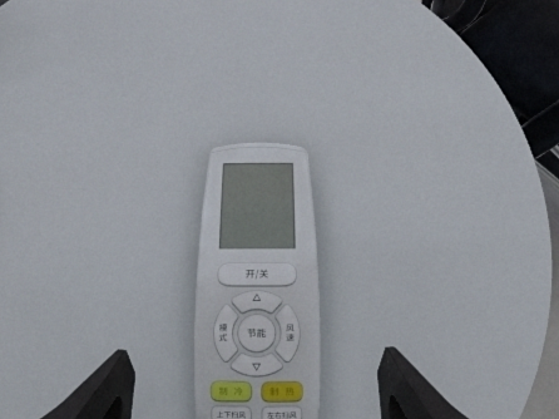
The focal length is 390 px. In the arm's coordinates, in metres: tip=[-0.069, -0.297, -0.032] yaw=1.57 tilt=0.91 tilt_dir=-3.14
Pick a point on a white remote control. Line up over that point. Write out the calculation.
White remote control: pixel (268, 331)
Spot straight below the gripper: (256, 364)
Error right in the picture ≈ 0.005 m
Error up in the picture ≈ 0.013 m
Picture right, in the arm's axes = (cos(yaw), sin(yaw)) = (cos(1.57), sin(1.57)) = (0.001, 1.000)
Picture up, in the arm's axes = (-sin(yaw), cos(yaw)) = (-1.000, 0.001)
Move = error right × picture right + error up × picture up = 0.005 × (0.001, 1.000) + 0.013 × (-1.000, 0.001) = (-0.013, 0.005) m
New position = tip + move = (-0.069, -0.297) + (-0.013, 0.005) = (-0.082, -0.292) m
Length of the move = √((-0.013)² + 0.005²) = 0.014 m
Already lined up (within 0.02 m)? 0.014 < 0.02, so yes
